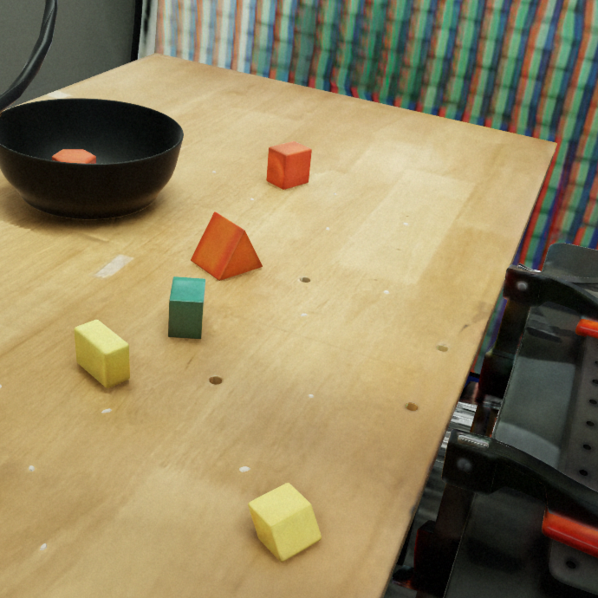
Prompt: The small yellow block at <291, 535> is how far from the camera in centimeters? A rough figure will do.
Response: 41 cm

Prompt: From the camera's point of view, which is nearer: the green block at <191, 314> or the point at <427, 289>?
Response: The green block at <191, 314>

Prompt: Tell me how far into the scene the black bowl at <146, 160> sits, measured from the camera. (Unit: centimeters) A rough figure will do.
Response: 68 cm

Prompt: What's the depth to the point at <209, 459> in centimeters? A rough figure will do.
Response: 47 cm

